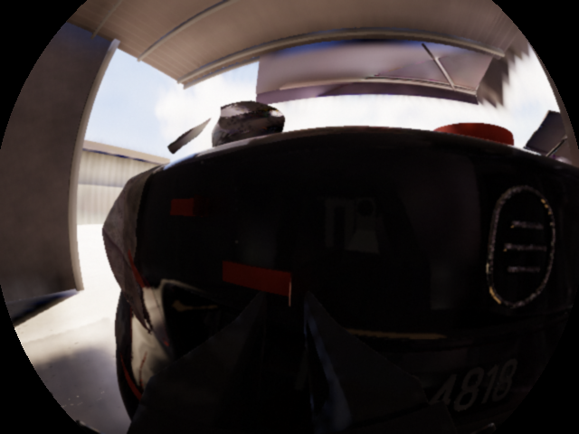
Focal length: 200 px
The end effector points straight at the spot at pixel [307, 173] after shifting 1 centimeter right and 6 centimeters up.
The gripper-frame move from the fingertips to the spot at pixel [273, 382] is 2 centimeters left, 15 centimeters down and 1 centimeter forward.
Depth-wise, along the approach, the orange tape strip at [244, 277] lies in front of the fingers by 3 centimeters.
Distance from the fingertips to the spot at pixel [109, 250]: 37 centimeters.
In the left-right direction, the orange tape strip at [244, 277] is displaced from the claw by 3 centimeters left.
